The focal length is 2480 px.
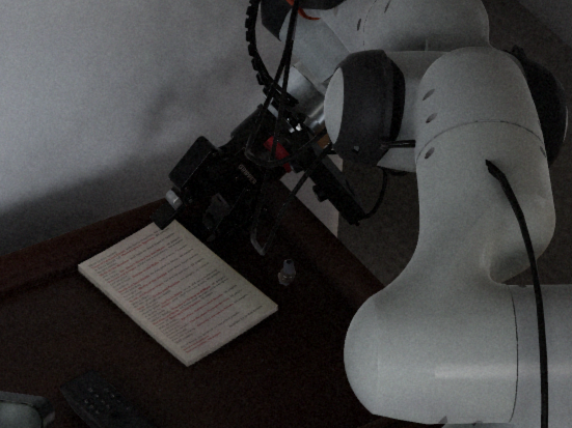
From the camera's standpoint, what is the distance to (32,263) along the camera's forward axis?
104.67 inches

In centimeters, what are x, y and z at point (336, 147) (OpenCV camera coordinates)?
(4.5, -5.9, 219.9)

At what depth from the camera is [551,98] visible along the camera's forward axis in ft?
7.201

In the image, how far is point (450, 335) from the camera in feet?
6.275

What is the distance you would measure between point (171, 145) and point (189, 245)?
0.221 m

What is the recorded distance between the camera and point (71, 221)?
9.362 feet

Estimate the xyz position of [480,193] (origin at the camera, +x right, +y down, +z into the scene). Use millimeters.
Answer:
(156, -17, 1998)

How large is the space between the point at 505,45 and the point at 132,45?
152.5 cm

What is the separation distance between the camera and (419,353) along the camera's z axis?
1.910 meters

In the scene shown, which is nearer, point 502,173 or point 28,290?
point 502,173

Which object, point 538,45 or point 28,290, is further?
point 538,45

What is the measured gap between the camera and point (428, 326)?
1915 mm

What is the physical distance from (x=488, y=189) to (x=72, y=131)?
34.42 inches

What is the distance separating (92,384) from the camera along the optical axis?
2.508 metres

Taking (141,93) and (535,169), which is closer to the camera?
(535,169)

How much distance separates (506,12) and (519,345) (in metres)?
2.384

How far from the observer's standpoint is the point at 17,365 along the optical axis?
100.91 inches
